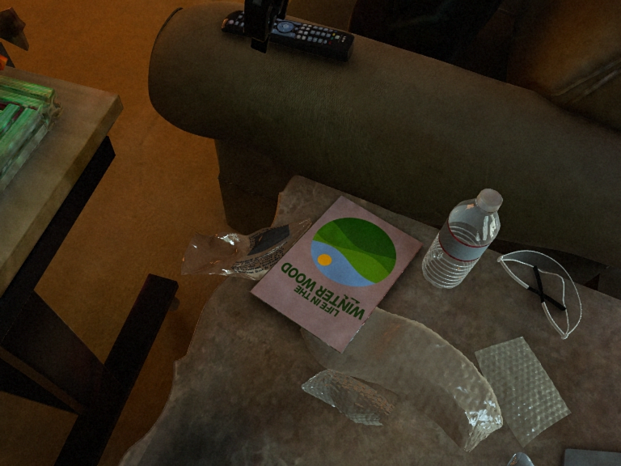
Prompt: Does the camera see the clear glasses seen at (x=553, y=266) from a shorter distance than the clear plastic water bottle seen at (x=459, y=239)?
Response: No.

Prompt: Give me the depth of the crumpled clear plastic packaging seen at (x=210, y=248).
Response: About 28.7 inches.

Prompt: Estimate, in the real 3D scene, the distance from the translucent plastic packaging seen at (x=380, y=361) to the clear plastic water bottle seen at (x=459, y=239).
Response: About 7.2 inches.

